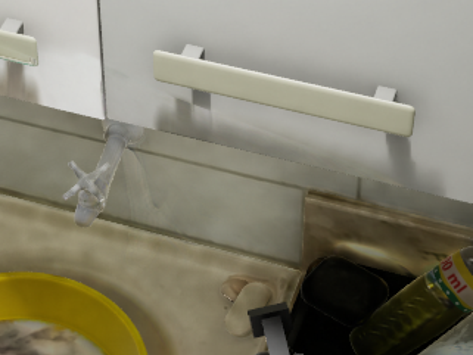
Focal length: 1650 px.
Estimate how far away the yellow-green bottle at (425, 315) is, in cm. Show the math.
Real span ≈ 6.3 cm
Endpoints: (405, 287), (438, 334)
Apparent span = √((438 - 405)² + (334 - 287)²) = 57 px
Depth = focal length × real span / apparent span = 1650 × 6.3 / 57 = 182.4 cm
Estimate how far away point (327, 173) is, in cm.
188.1
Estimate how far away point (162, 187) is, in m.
2.004
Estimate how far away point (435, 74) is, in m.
1.287
